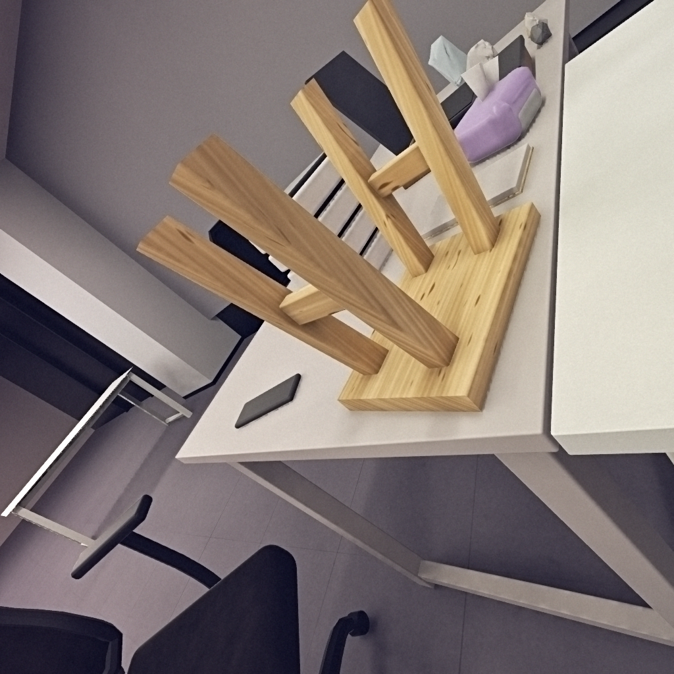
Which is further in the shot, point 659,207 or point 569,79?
point 569,79

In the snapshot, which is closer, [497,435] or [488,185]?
[497,435]

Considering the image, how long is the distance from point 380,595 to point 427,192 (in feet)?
3.539

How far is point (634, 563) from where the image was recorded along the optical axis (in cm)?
41.8

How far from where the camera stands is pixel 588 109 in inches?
18.58

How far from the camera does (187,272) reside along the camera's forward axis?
0.986 ft

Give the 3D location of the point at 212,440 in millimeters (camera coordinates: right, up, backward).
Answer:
(-217, -179, -658)

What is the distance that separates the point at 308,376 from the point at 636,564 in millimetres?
438

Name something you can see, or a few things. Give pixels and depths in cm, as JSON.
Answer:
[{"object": "tissue pack", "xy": [495, 118], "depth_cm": 54.3}, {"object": "wooden stool", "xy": [441, 330], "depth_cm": 30.7}, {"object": "flat square slab", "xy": [495, 179], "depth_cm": 50.2}, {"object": "phone", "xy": [266, 400], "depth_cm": 57.3}]

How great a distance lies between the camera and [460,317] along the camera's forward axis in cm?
33.9

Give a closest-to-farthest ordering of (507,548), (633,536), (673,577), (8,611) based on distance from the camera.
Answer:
(633,536) < (673,577) < (8,611) < (507,548)

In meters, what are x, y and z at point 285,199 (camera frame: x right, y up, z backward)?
(-0.031, 0.083, -0.227)

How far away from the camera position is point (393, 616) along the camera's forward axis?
3.333 ft

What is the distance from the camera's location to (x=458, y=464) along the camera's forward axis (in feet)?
3.891

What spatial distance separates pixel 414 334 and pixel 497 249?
154mm

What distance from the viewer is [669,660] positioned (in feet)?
2.083

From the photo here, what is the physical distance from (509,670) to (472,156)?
0.993 metres

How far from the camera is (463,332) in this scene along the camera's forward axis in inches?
12.70
